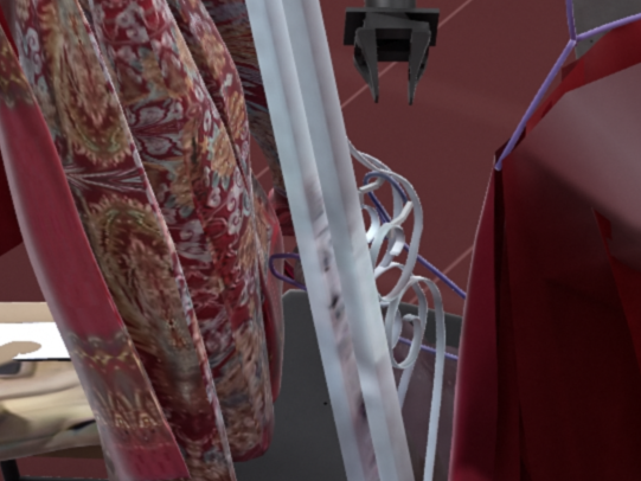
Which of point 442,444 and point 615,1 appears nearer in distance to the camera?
point 442,444

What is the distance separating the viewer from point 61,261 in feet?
12.69

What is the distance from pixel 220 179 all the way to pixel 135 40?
0.667 feet

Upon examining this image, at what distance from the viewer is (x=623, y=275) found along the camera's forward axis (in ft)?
11.37

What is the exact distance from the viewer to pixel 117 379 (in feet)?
12.85

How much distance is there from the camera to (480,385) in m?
3.59

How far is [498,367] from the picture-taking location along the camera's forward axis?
3594mm

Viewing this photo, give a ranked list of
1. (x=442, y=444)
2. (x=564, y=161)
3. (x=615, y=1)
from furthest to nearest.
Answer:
(x=615, y=1), (x=442, y=444), (x=564, y=161)

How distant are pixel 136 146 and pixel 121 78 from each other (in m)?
0.08

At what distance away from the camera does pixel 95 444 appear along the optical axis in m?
4.86

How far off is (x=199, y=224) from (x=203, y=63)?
16.2 cm

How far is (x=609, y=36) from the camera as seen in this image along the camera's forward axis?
11.603ft

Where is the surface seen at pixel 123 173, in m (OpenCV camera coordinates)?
(-0.188, -0.064, 3.896)

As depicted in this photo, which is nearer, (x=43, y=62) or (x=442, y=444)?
(x=43, y=62)

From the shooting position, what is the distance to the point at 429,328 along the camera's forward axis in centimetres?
481.4

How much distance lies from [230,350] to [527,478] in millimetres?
579

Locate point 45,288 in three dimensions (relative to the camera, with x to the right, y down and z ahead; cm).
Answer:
(-26.3, 4.6, 390.3)
